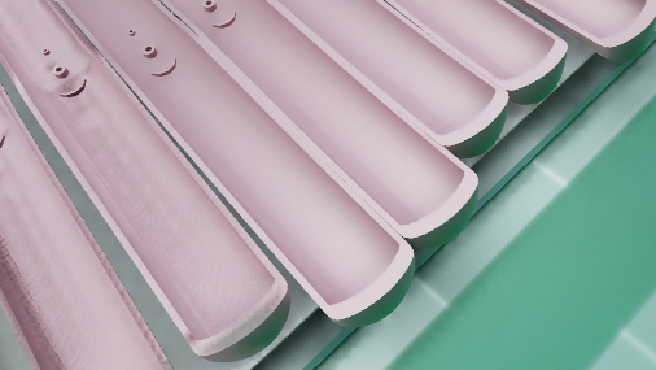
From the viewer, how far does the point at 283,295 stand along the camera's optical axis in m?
0.152

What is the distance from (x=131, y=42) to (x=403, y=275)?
145mm

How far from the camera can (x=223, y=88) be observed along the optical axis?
20.2cm

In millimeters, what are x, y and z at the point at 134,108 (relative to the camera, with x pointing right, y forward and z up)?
(-64, 199, 26)

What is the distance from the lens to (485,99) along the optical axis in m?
0.181

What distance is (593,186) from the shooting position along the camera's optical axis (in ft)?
0.648

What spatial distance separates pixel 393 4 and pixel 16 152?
140 mm

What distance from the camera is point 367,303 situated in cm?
14.7

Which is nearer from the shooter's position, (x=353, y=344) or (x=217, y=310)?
(x=217, y=310)

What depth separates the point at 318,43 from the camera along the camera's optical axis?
197 millimetres

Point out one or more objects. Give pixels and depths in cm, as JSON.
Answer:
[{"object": "long pink trough", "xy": [315, 210], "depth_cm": 17.4}]

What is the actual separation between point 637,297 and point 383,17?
0.130 m

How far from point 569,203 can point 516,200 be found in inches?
0.74

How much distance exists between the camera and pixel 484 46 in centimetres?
19.8

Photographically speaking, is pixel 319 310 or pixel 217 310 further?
pixel 319 310

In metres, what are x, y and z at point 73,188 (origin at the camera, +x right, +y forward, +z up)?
(-0.084, 0.197, -0.002)

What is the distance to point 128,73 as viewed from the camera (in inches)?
8.25
